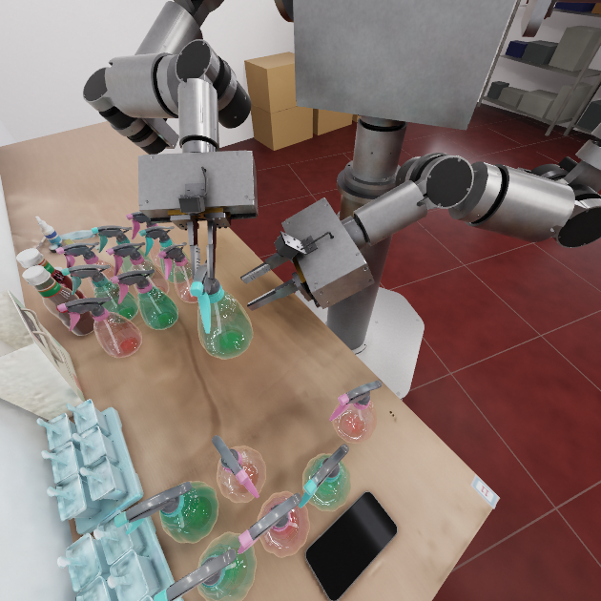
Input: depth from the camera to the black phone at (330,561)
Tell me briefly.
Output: Depth: 493 mm.
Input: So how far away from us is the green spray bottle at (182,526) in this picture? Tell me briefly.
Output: It's 451 mm away.
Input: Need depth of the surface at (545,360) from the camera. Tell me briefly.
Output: Around 1554 mm.
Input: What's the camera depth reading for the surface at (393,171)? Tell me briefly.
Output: Approximately 662 mm.
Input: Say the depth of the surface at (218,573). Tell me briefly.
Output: 380 mm from the camera.
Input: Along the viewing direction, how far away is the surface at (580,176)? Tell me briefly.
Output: It's about 452 mm away.
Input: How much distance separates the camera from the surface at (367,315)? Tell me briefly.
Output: 1022 mm from the camera.
